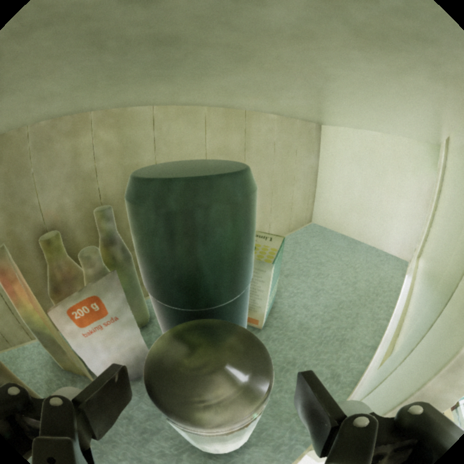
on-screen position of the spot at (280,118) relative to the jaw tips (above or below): above
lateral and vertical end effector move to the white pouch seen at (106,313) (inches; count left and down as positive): +4, -1
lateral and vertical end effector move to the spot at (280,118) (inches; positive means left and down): -4, -13
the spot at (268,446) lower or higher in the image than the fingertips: lower
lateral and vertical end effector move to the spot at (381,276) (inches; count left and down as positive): -12, +0
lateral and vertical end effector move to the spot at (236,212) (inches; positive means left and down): +0, -3
